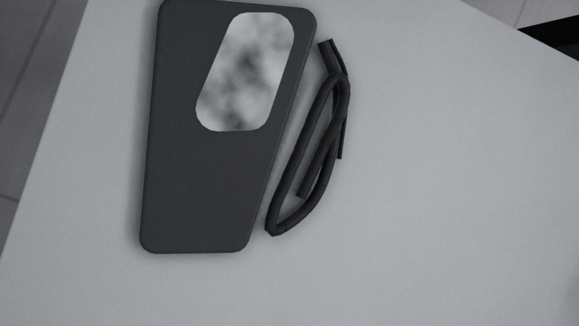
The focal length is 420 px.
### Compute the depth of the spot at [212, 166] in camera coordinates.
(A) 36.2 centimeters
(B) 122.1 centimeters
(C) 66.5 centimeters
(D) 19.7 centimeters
D

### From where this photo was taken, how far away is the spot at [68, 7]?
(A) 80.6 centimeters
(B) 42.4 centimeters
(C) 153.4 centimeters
A

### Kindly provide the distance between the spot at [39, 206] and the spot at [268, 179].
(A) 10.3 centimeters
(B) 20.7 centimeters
A

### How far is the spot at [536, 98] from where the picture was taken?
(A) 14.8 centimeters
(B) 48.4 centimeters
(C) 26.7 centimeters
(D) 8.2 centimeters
C

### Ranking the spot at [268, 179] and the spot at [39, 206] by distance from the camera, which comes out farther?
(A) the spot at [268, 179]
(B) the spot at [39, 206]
A

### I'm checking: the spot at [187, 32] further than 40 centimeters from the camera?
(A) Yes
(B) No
B

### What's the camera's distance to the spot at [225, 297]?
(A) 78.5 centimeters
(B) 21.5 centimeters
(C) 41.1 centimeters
B

